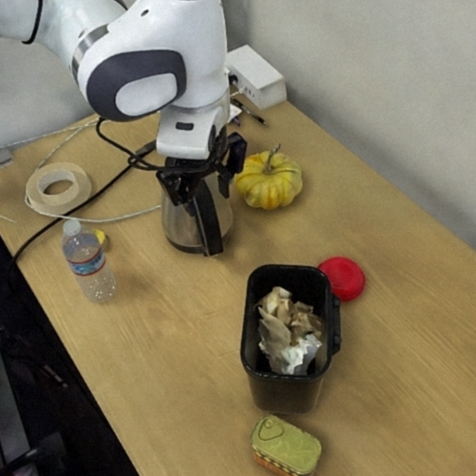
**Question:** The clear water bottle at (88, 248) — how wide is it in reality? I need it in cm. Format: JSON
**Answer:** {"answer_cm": 6}

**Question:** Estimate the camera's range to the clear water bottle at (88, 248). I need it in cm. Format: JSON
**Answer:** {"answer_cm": 92}

